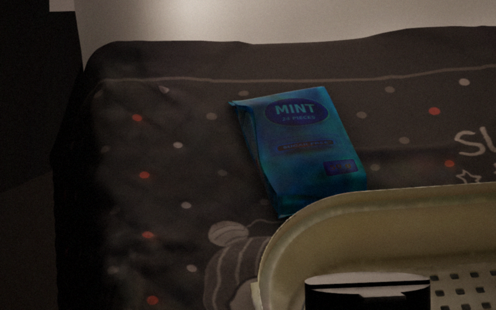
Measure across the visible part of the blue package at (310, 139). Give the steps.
Physical size ≈ 8.1 cm
Opposite edges: (254, 164), (343, 126)
Size in pixels = √((343 - 254)² + (164 - 126)²) = 97 px
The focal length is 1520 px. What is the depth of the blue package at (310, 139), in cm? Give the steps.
Distance = focal length · physical size / size in pixels = 1520 · 8.1 / 97 = 126.9 cm
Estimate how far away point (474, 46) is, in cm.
139.2
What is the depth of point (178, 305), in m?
1.132
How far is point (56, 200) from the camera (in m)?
1.370
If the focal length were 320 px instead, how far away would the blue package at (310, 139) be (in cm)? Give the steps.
Distance = focal length · physical size / size in pixels = 320 · 8.1 / 97 = 26.7 cm
